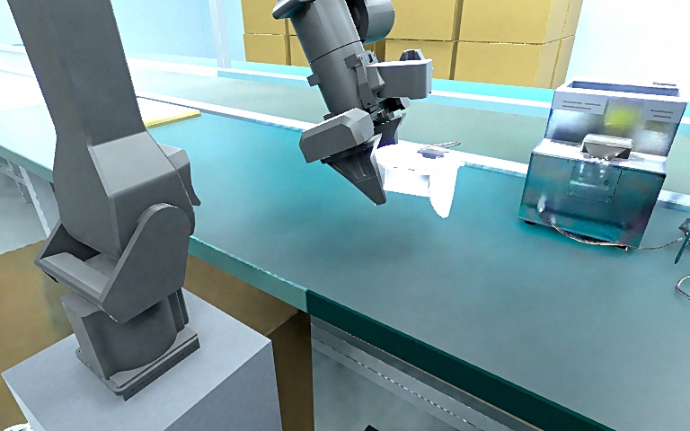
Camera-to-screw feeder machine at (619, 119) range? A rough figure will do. 44 cm
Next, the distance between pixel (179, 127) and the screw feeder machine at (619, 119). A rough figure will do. 83 cm
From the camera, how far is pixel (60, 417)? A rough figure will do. 26 cm
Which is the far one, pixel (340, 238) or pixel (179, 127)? Pixel (179, 127)
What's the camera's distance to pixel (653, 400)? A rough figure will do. 27 cm
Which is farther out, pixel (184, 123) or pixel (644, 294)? Pixel (184, 123)
